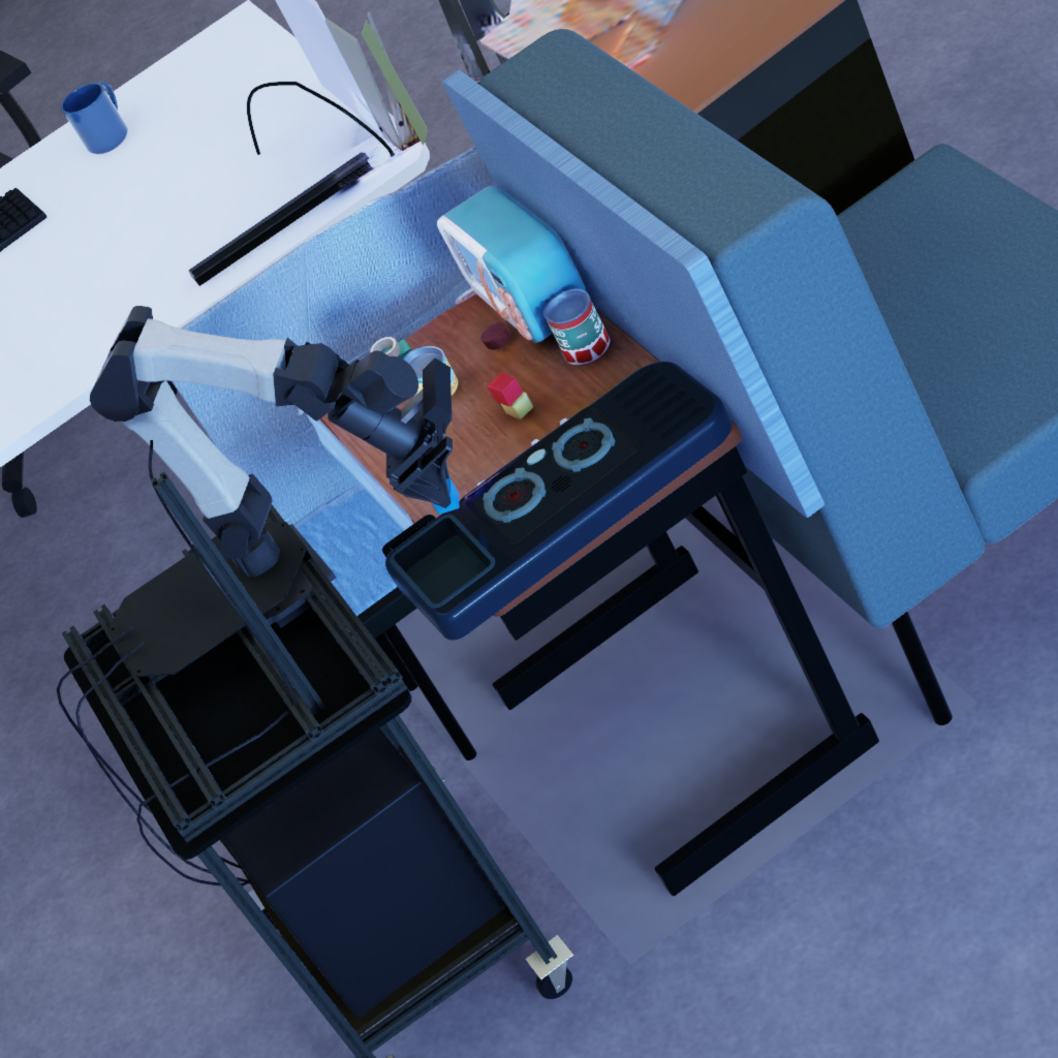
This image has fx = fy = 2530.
Estimate the actual length of the toy stove at column 614, row 443.
a) 1.9m
b) 0.9m
c) 3.8m
d) 0.5m
d
what depth is the toy stove at column 614, row 443 at
a) 0.7m
b) 0.4m
c) 1.6m
d) 3.3m
d
I'm curious how long the tomato sauce can at column 571, row 319 is.
a) 0.1m
b) 0.2m
a
Is the tomato sauce can at column 571, row 319 small enough across to fit a 0.15m opening?
a) No
b) Yes
b
So how far away from us is the blue mug in this picture?
a) 2.6m
b) 4.3m
b
Say the depth of the tomato sauce can at column 571, row 319.
a) 12.2m
b) 5.2m
c) 3.4m
d) 8.0m
c
